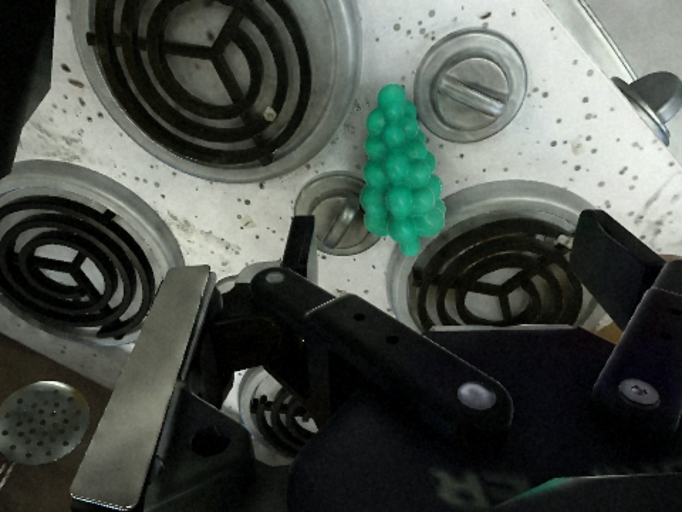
The oven knob at [657, 88] lies at roughly 10.7 in from the camera.
From the viewpoint of this photo, the teal toy at [408, 177] is 8.9 in away.
How much farther the hanging utensil at [66, 393] is than the surface at [141, 13] from the camera: 2.7 in.
For the surface at [76, 347] versus the hob knob at [479, 80], the deeper object is the surface at [76, 347].
From the viewpoint of this photo, the surface at [506, 455] is 2.8 in away.
From the lens, the surface at [54, 478] is about 12.4 in away.
From the lens, the surface at [19, 360] is about 13.7 in away.
The surface at [137, 299] sits 12.5 in from the camera.
